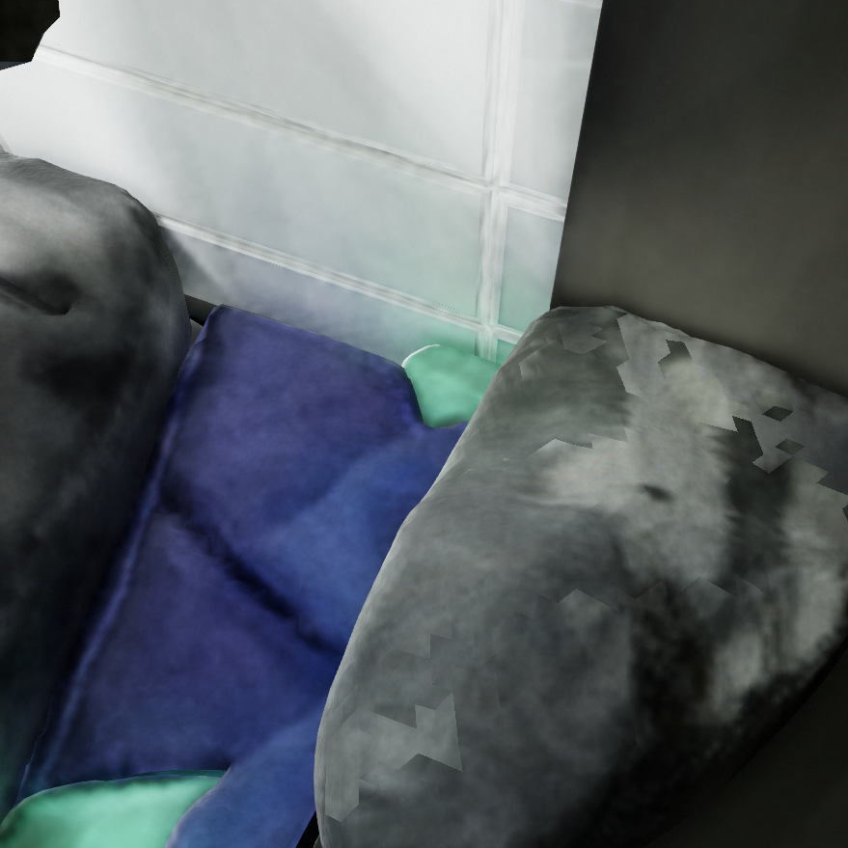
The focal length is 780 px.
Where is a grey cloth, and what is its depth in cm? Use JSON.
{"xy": [727, 548], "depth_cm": 20.0}
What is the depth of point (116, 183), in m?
0.336
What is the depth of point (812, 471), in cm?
22.3
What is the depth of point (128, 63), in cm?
27.4
